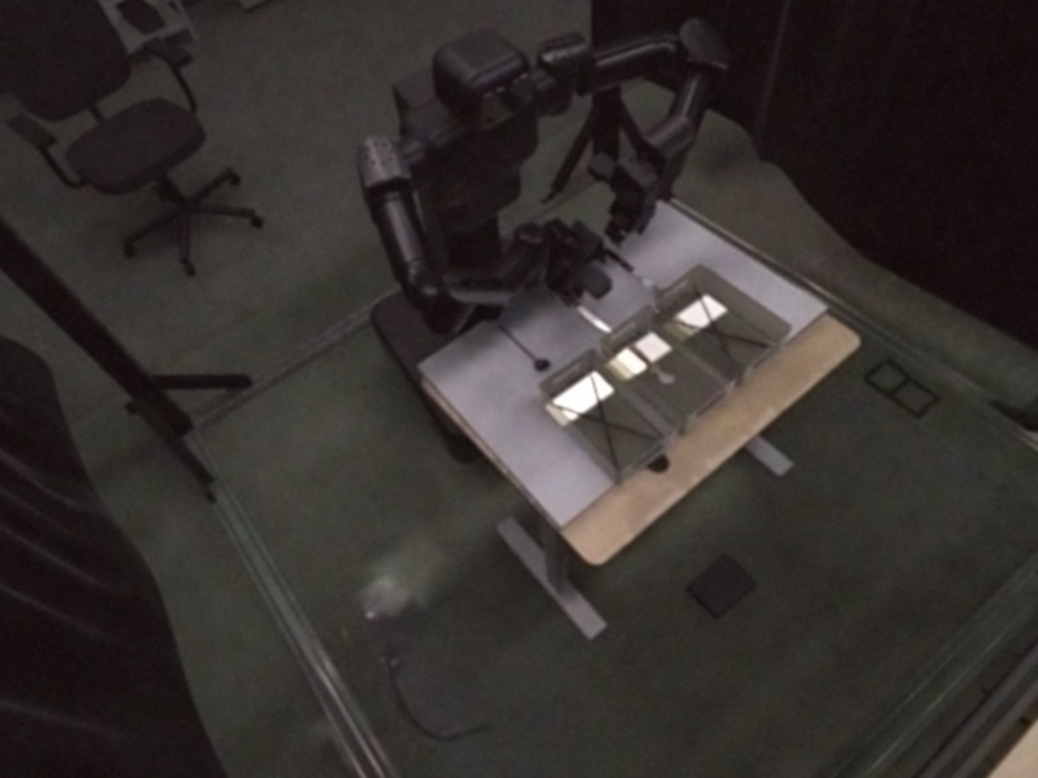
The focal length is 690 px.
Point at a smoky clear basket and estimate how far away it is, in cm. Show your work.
Pixel: (729, 311)
Opposite edges: (681, 276), (769, 360)
Apparent size = √((769 - 681)² + (360 - 276)²) = 122 px
Real size ≈ 27.2 cm
Distance from the camera = focal length · real size / apparent size = 690 · 27.2 / 122 = 153.8 cm
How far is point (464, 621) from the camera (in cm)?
189.2
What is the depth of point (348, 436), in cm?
228.0
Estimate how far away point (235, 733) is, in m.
1.797
